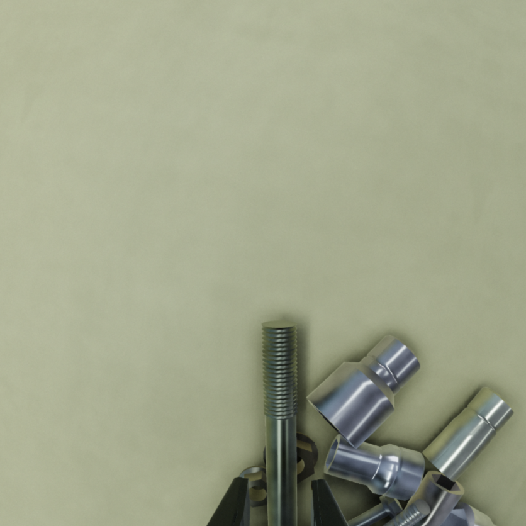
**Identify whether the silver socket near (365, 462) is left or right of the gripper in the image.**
right

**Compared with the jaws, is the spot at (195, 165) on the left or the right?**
left

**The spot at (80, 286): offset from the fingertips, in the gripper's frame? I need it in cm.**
left 5.6 centimetres; up 5.4 centimetres; forward 2.0 centimetres

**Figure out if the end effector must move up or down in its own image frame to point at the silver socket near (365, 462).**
up

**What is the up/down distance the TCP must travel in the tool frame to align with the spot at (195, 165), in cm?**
up 8.6 centimetres

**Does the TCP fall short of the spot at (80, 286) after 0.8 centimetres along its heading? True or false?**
true

